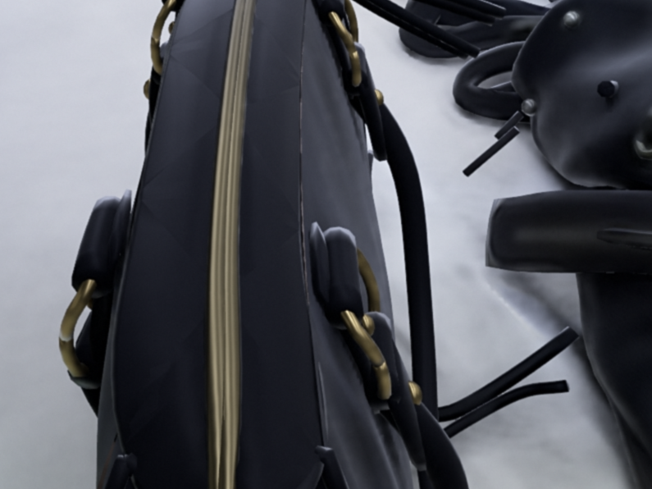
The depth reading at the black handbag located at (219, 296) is 205 mm.
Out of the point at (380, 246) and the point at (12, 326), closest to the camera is the point at (380, 246).
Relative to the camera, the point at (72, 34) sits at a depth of 737 mm.
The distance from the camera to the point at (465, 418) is 421 mm.
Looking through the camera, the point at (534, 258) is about 467 mm away.
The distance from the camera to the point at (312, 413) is 194 mm.
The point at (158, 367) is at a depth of 192 mm.
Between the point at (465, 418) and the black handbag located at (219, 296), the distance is 237 mm.
